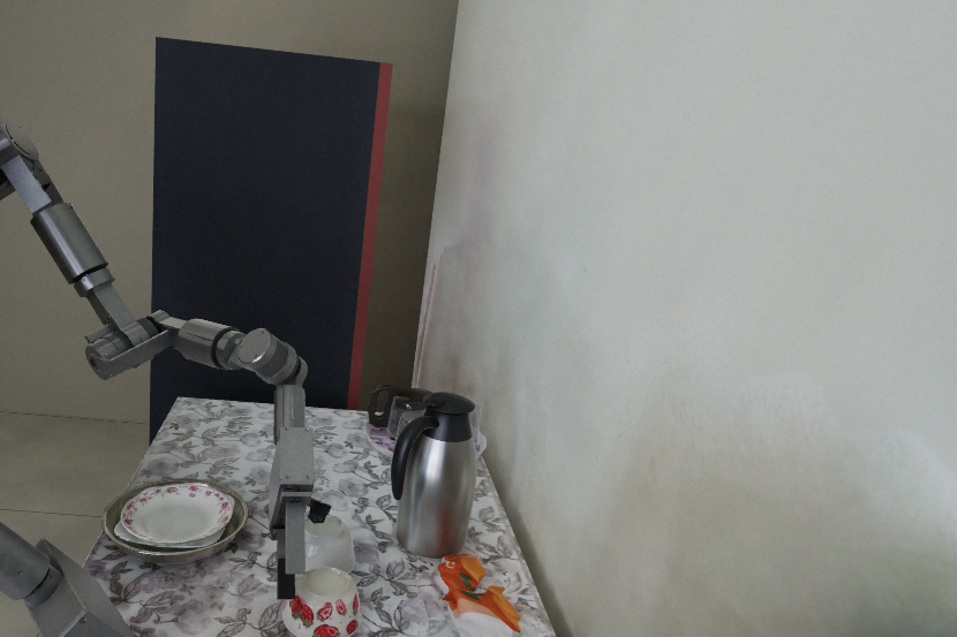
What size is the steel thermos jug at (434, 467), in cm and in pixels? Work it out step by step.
True span ≈ 25.0 cm
Opposite edges: (434, 416), (434, 558)
Span in pixels = 558 - 416 = 142 px
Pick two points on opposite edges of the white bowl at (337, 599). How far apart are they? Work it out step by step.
True span ≈ 10.8 cm
Opposite edges: (284, 605), (360, 605)
Span in pixels = 360 - 284 = 76 px
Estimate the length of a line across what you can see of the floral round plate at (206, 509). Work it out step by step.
True span ≈ 18.2 cm
Opposite edges: (121, 513), (232, 513)
Span in pixels = 232 - 121 = 111 px
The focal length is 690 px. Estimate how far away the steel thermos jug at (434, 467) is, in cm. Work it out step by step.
Distance from the camera = focal length × true span / span in pixels = 690 × 25.0 / 142 = 121.5 cm
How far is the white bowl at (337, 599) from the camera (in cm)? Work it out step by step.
Distance from the camera = focal length × true span / span in pixels = 690 × 10.8 / 76 = 98.1 cm
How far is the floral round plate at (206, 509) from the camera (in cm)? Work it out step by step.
Distance from the camera = focal length × true span / span in pixels = 690 × 18.2 / 111 = 113.1 cm
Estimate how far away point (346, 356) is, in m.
1.87
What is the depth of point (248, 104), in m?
1.69
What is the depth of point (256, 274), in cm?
180.2
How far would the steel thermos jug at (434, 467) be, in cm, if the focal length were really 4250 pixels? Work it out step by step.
Distance from the camera = focal length × true span / span in pixels = 4250 × 25.0 / 142 = 748.2 cm
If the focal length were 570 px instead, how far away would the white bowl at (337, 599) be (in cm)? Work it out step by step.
Distance from the camera = focal length × true span / span in pixels = 570 × 10.8 / 76 = 81.0 cm
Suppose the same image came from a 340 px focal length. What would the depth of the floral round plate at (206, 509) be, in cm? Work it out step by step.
Distance from the camera = focal length × true span / span in pixels = 340 × 18.2 / 111 = 55.7 cm
